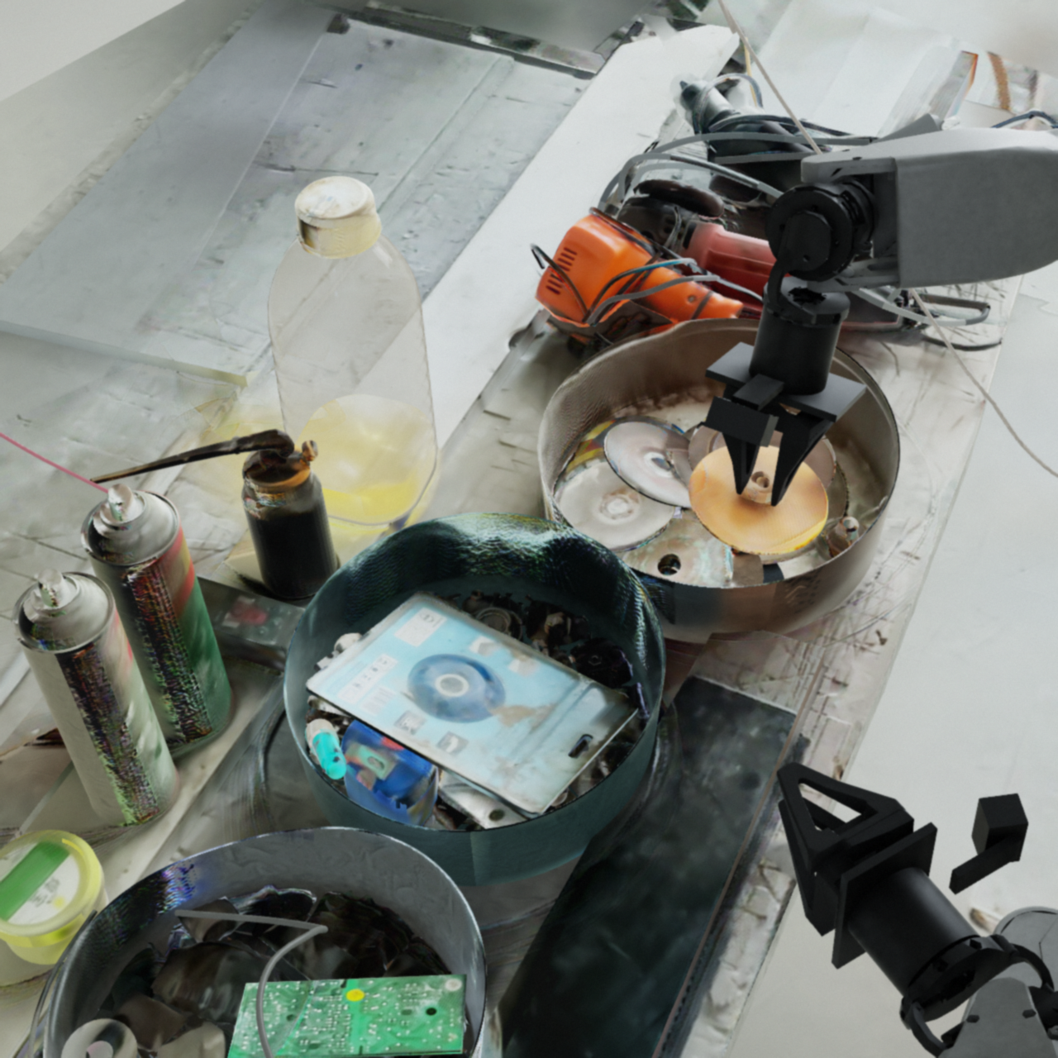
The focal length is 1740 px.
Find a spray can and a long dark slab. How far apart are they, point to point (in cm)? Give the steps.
Spray can: at (67, 655), depth ≈ 111.2 cm
Long dark slab: at (612, 917), depth ≈ 120.5 cm
Offset in the image plane ≈ 39.9 cm
Depth offset = 120.5 − 111.2 = 9.3 cm
Distance = √(offset in the image plane² + depth offset²) = √(39.9² + 9.3²) = 41.0 cm
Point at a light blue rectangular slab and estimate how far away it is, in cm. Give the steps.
Position in the image: (456, 697)
Edge pixels: (358, 639), (589, 763)
Apparent size = √((589 − 358)² + (763 − 639)²) = 262 px
Real size ≈ 20.4 cm
Depth = focal length × real size ÷ apparent size = 1740 × 20.4 ÷ 262 = 135.5 cm
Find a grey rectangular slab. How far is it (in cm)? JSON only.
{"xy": [193, 300], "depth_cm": 163.6}
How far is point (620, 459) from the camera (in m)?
1.429
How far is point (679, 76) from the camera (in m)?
1.745
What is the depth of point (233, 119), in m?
1.822
